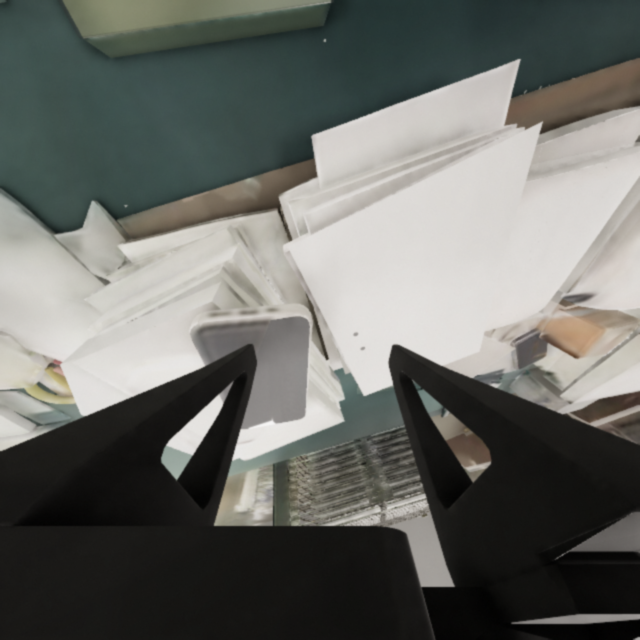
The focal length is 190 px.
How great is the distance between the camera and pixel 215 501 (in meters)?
0.069

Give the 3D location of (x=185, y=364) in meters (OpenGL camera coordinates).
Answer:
(-0.103, -0.034, -0.145)

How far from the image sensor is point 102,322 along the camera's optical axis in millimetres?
170

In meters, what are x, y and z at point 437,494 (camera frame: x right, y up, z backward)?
(0.042, -0.062, -0.067)

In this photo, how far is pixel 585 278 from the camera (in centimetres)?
30.5

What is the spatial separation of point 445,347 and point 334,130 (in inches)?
10.10

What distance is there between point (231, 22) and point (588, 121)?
365 millimetres

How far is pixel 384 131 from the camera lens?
0.159 m

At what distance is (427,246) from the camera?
152mm

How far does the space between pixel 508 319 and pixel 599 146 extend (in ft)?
0.733

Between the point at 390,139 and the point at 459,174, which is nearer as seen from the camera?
the point at 459,174

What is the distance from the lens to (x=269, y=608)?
0.020 metres

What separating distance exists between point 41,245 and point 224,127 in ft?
0.754

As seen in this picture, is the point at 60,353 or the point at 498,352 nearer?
the point at 60,353

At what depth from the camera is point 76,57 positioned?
0.479 feet

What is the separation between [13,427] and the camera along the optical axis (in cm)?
35.3

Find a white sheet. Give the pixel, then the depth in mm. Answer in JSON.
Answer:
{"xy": [429, 274], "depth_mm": 169}
